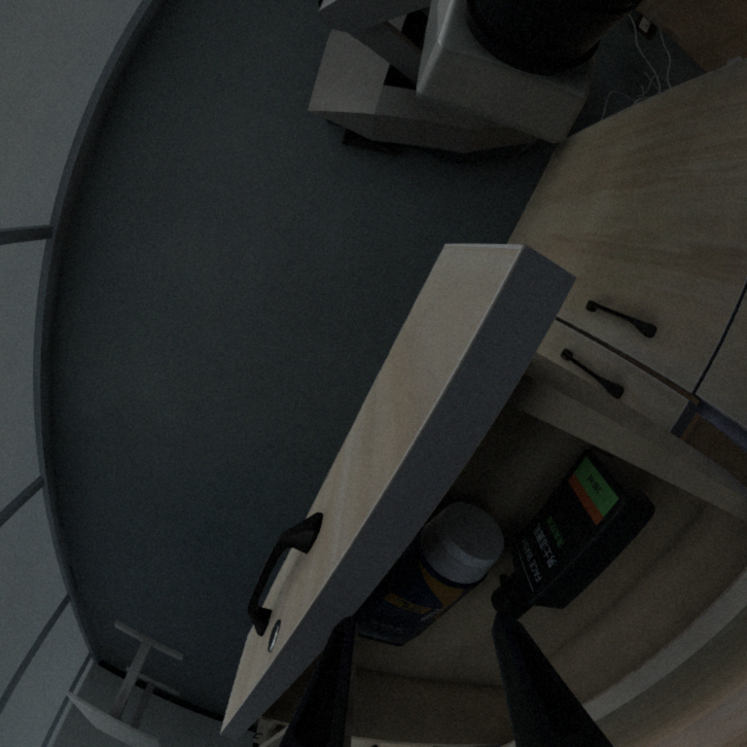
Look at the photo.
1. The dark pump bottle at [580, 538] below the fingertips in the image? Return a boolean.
False.
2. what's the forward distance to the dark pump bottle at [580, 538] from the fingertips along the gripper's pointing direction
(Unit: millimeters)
91mm.
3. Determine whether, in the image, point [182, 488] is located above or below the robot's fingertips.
Above.
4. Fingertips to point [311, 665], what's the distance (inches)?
12.8in.
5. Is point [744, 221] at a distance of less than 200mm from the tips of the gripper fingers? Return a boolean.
False
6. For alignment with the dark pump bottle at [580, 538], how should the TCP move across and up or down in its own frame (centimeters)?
Right: 10.5cm and down: 3.0cm.
